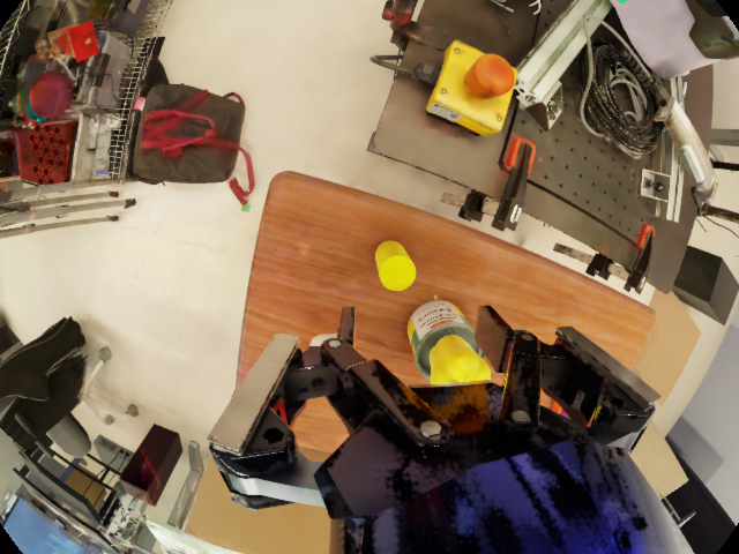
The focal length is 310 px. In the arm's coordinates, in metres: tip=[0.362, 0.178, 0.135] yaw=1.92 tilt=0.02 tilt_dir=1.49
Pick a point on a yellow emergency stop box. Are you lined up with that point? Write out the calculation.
Yellow emergency stop box: pixel (458, 87)
Spot straight below the gripper: (399, 275)
Error right in the picture: about 0.061 m
Error up in the picture: about 0.166 m
Picture right, in the arm's axes = (cos(yaw), sin(yaw)) = (cos(1.92), sin(1.92)) = (-0.342, 0.940)
Picture up, in the arm's axes = (-sin(yaw), cos(yaw)) = (-0.940, -0.342)
Move = error right * picture right + error up * picture up = 0.061 * (-0.342, 0.940) + 0.166 * (-0.940, -0.342) = (-0.177, 0.001) m
Target = tip + move = (0.362, 0.178) + (-0.177, 0.001) = (0.185, 0.179) m
Length of the move = sqrt((-0.177)^2 + 0.001^2) = 0.177 m
Lined up (within 0.02 m)? 0.177 >= 0.02, so no
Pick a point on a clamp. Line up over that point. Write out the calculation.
Clamp: pixel (646, 233)
Spot straight below the gripper: (399, 275)
Error right in the picture: about 0.394 m
Error up in the picture: about 0.035 m
Picture right, in the arm's axes = (cos(yaw), sin(yaw)) = (cos(1.92), sin(1.92)) = (-0.342, 0.940)
Picture up, in the arm's axes = (-sin(yaw), cos(yaw)) = (-0.940, -0.342)
Move = error right * picture right + error up * picture up = 0.394 * (-0.342, 0.940) + 0.035 * (-0.940, -0.342) = (-0.168, 0.358) m
Target = tip + move = (0.362, 0.178) + (-0.168, 0.358) = (0.194, 0.536) m
Length of the move = sqrt((-0.168)^2 + 0.358^2) = 0.395 m
Lined up already (within 0.02 m)? 0.395 >= 0.02, so no
